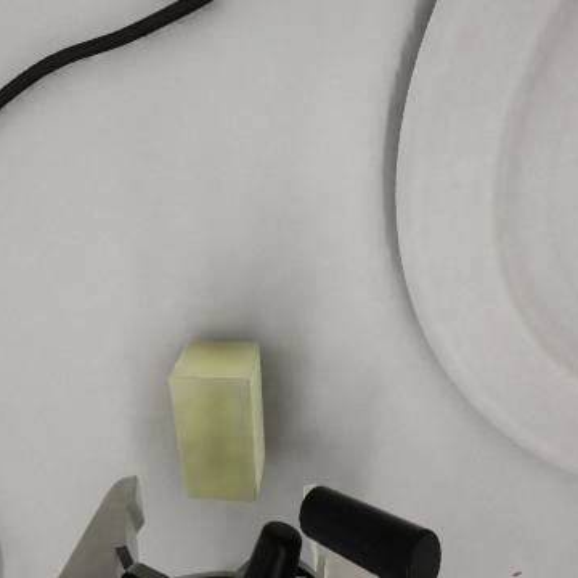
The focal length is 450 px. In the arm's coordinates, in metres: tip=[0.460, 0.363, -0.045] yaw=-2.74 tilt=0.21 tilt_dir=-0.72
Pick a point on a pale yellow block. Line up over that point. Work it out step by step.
Pale yellow block: pixel (232, 415)
Where the gripper would land: (251, 458)
Gap right in the picture ≈ -0.005 m
Gap up in the picture ≈ 0.013 m
Picture right, in the arm's axes = (cos(yaw), sin(yaw)) = (cos(-2.74), sin(-2.74)) = (-0.920, -0.391)
Picture up, in the arm's axes = (-sin(yaw), cos(yaw)) = (0.391, -0.920)
Move = gap right × picture right + gap up × picture up = -0.005 × (-0.920, -0.391) + 0.013 × (0.391, -0.920) = (0.010, -0.010) m
Goal = tip + move = (0.460, 0.363) + (0.010, -0.010) = (0.470, 0.353) m
Length of the move = √(0.010² + (-0.010)²) = 0.014 m
Lined up already (within 0.02 m)? 0.014 < 0.02, so yes
